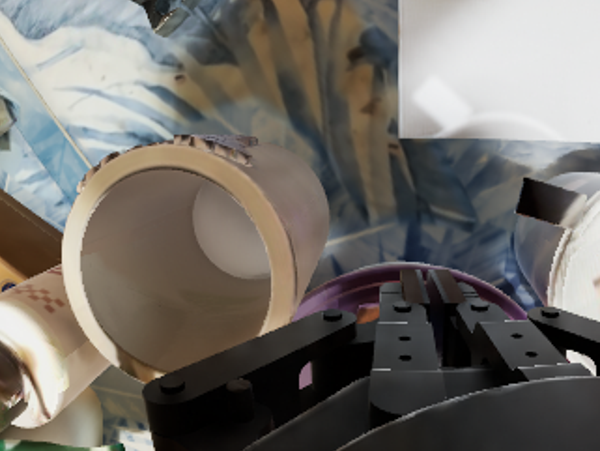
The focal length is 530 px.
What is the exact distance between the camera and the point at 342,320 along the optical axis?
0.418 feet

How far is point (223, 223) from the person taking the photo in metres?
0.340

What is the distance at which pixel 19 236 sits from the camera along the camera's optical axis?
329mm

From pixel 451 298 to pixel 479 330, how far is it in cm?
3.4

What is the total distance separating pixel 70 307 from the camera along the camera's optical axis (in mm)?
216

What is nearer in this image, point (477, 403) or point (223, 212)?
point (477, 403)

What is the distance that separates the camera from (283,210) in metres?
0.199

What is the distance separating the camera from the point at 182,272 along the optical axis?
0.303 meters

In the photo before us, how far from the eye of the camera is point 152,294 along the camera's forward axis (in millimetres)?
259

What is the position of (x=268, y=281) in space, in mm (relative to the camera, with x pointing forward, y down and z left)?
(332, 35, 20)

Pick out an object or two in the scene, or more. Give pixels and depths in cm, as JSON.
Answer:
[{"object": "white paper sheet", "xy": [528, 36], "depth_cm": 30.0}, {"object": "off-white cylindrical container", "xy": [137, 236], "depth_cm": 25.9}]

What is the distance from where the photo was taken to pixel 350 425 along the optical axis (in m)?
0.083

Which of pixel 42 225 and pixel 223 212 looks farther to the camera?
pixel 42 225

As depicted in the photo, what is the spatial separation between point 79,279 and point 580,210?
0.717 feet

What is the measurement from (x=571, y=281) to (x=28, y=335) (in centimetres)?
23.9

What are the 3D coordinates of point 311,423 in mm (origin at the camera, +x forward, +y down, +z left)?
(85, 33, -1)

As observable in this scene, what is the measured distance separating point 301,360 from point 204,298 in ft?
0.622

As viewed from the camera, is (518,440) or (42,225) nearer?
(518,440)
